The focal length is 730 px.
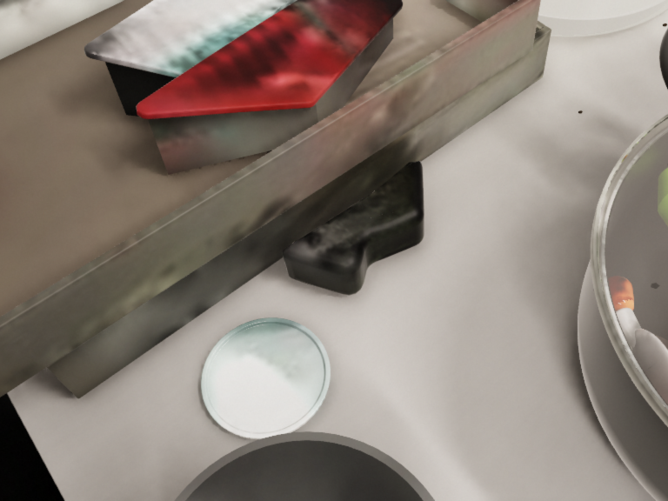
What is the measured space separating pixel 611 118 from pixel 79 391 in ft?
1.332

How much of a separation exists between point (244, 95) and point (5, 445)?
45.8 cm

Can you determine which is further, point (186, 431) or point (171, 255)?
point (186, 431)

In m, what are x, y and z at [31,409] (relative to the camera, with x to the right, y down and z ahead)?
(-0.181, 0.095, 0.444)

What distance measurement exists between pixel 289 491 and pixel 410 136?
9.81 inches

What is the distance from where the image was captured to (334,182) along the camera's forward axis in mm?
468

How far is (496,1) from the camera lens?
19.76 inches

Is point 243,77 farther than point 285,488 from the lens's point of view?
Yes

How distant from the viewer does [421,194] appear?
0.467 m

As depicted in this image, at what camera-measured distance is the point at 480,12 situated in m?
0.521

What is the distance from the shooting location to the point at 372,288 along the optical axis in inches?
18.42

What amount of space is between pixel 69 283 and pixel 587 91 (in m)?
0.393

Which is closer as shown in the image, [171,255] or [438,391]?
[171,255]

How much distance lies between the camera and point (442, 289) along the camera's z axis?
463 millimetres

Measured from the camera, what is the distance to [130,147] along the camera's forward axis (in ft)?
1.550

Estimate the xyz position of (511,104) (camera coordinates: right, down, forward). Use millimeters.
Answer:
(132, -109, 545)

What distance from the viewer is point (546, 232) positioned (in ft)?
1.571
